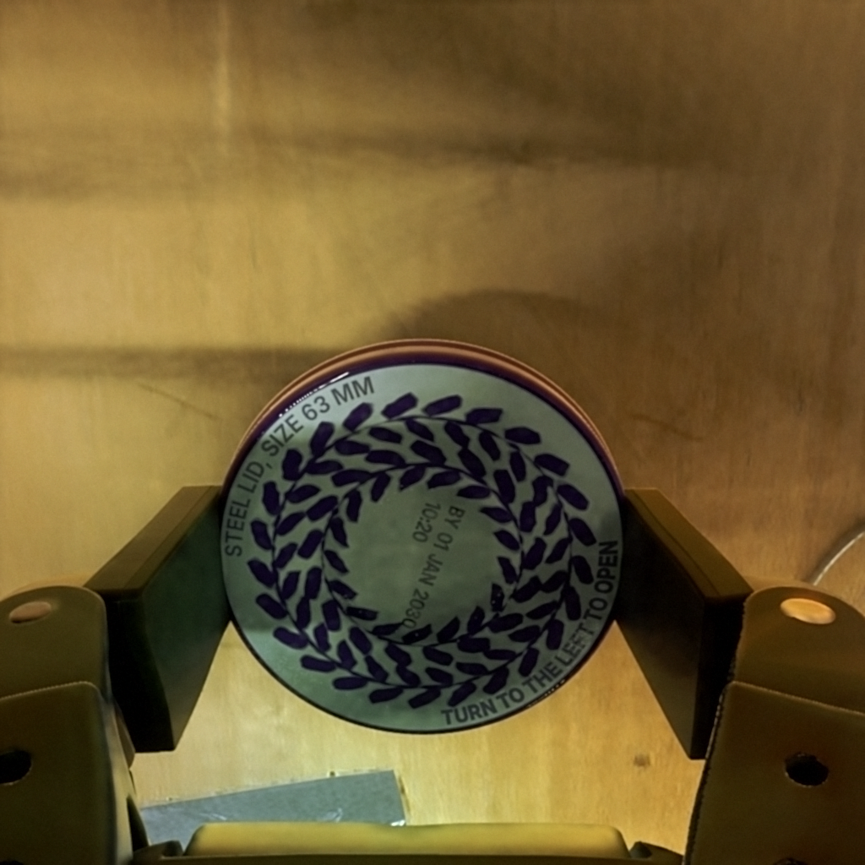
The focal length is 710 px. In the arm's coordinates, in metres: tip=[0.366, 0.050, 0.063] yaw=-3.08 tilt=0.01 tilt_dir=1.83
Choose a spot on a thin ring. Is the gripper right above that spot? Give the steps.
Thin ring: at (821, 565)
Spot straight below the gripper: (425, 457)
Error right in the picture ≈ 0.094 m
Error up in the picture ≈ -0.026 m
Picture right, in the arm's axes = (cos(yaw), sin(yaw)) = (cos(-3.08), sin(-3.08)) = (-0.998, -0.062)
Picture up, in the arm's axes = (-sin(yaw), cos(yaw)) = (0.062, -0.998)
Move = error right × picture right + error up × picture up = 0.094 × (-0.998, -0.062) + (-0.026) × (0.062, -0.998) = (-0.095, 0.020) m
New position = tip + move = (0.366, 0.050) + (-0.095, 0.020) = (0.271, 0.070) m
Length of the move = √((-0.095)² + 0.020²) = 0.097 m
Lined up (within 0.02 m)? 0.097 ≥ 0.02, so no
